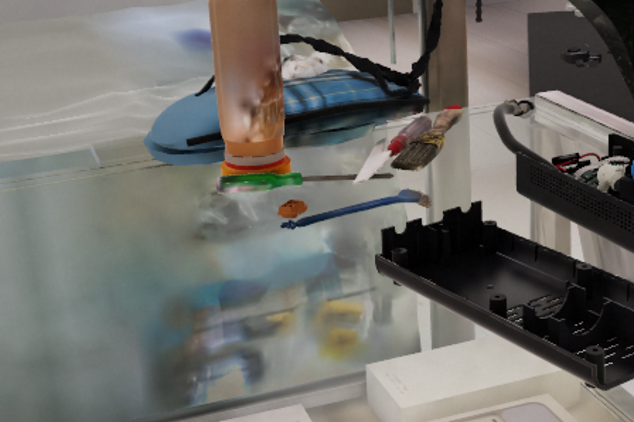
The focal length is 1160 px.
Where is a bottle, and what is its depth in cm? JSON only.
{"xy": [245, 128], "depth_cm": 85.6}
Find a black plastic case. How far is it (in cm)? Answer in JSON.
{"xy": [437, 257], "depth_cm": 70.3}
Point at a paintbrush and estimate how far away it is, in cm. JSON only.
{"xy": [423, 145], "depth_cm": 91.2}
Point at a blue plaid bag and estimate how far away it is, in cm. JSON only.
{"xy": [317, 118], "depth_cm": 93.3}
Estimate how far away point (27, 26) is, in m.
1.846
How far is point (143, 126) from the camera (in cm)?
127.4
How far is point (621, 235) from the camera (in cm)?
70.9
